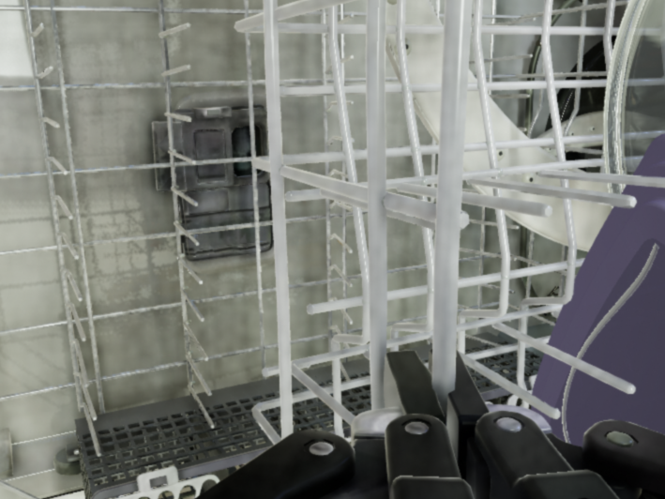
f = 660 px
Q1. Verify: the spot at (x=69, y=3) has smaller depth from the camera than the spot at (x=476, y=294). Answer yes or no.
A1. yes

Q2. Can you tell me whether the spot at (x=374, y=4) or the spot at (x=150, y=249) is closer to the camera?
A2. spot at (x=374, y=4)

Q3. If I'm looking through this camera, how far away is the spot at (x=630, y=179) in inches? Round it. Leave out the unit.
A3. 11

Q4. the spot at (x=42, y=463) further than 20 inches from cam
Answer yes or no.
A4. yes

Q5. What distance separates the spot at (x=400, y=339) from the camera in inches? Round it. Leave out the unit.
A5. 13

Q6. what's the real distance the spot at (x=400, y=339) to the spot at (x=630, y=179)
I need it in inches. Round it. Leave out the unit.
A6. 5

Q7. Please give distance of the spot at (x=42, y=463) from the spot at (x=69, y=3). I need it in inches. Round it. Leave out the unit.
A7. 16

